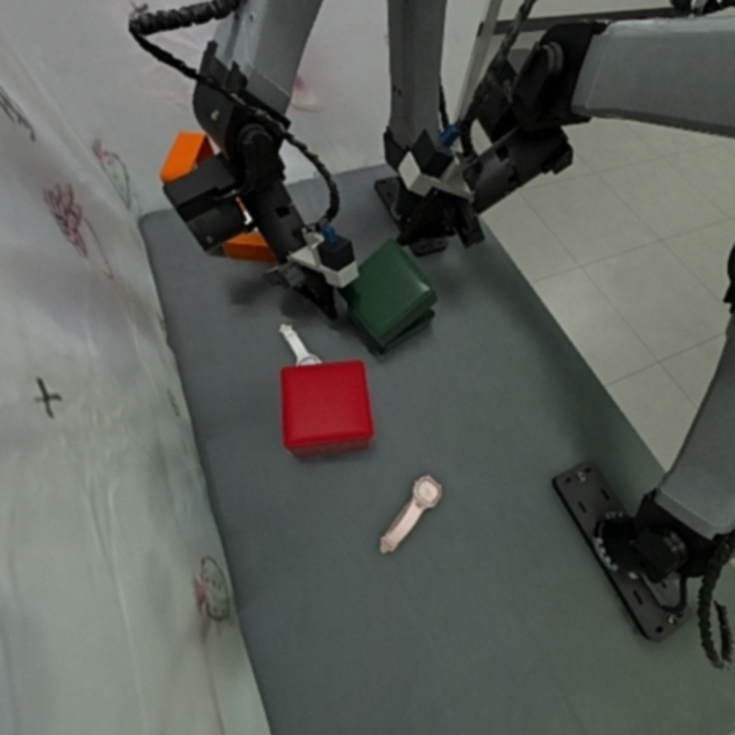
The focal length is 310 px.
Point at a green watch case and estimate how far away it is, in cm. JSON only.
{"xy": [388, 278], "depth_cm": 41.2}
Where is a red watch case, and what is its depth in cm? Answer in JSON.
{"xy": [311, 393], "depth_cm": 36.9}
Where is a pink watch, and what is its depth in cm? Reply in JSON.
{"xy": [428, 487], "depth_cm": 40.2}
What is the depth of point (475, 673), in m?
0.345
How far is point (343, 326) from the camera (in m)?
0.502
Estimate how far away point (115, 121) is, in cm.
44.8
